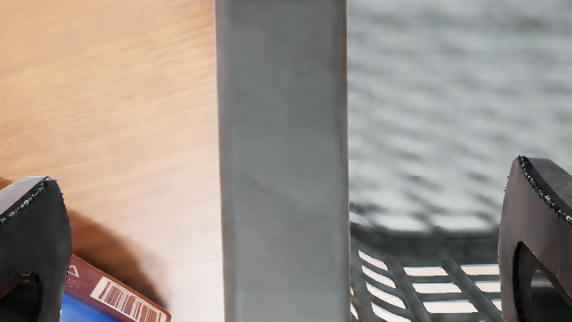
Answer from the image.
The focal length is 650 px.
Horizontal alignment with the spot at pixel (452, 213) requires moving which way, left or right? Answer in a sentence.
In the photo, the spot at pixel (452, 213) is found to the right of the gripper.
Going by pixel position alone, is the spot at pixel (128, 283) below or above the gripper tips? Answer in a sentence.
In the shot, the spot at pixel (128, 283) is below the gripper tips.
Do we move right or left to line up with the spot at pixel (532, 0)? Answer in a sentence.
For alignment with the spot at pixel (532, 0), the direction of travel is right.
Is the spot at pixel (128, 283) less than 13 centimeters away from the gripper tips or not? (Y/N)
N
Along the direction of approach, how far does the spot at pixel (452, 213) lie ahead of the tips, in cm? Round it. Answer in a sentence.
The approach-axis offset between the TCP and the spot at pixel (452, 213) is 20 centimeters.
